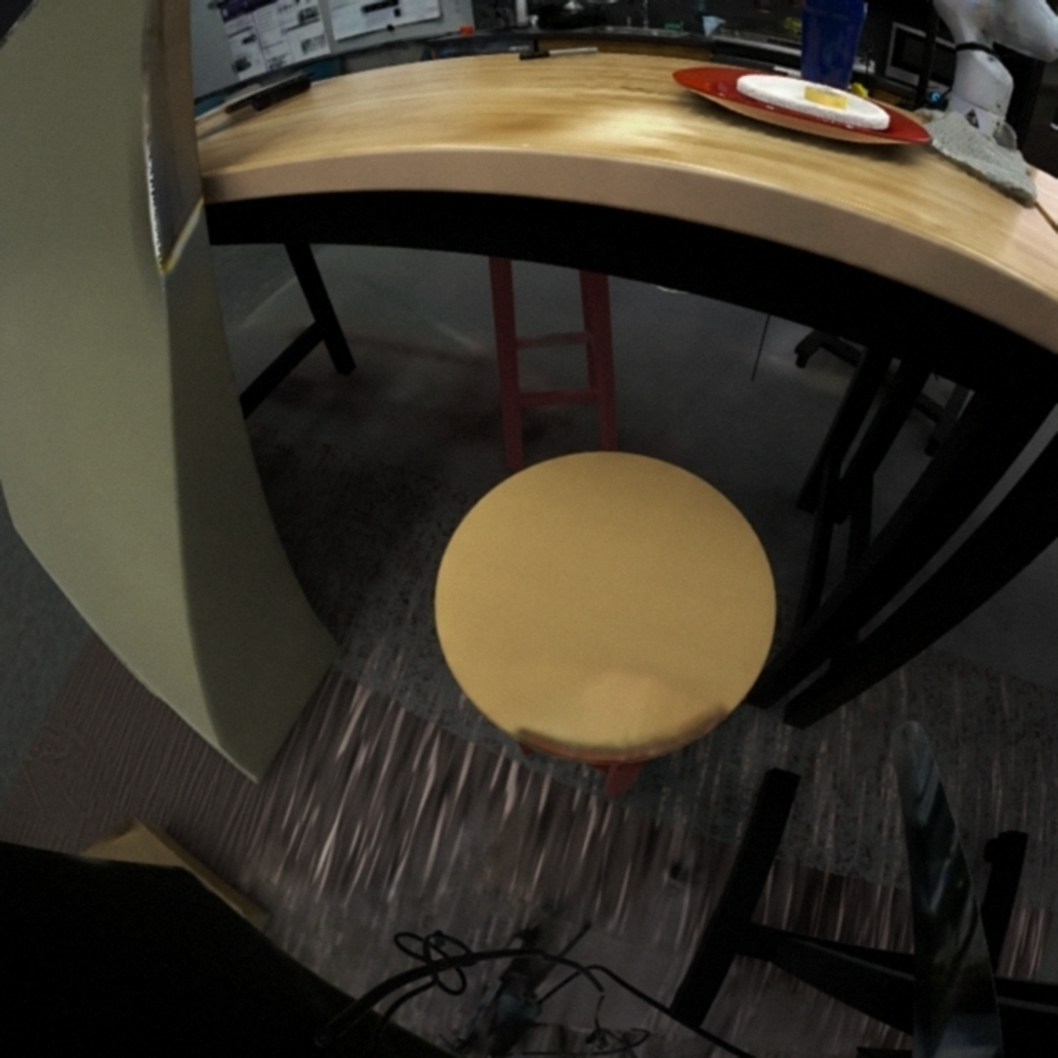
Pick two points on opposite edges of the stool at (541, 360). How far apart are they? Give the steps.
Real size ≈ 24.1 cm
Edges: (498, 364), (612, 354)
Apparent size = √((612 - 498)² + (364 - 354)²) = 114 px
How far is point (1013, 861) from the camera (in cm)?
59.8
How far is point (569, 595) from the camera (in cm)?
48.2
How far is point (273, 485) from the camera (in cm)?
141.1
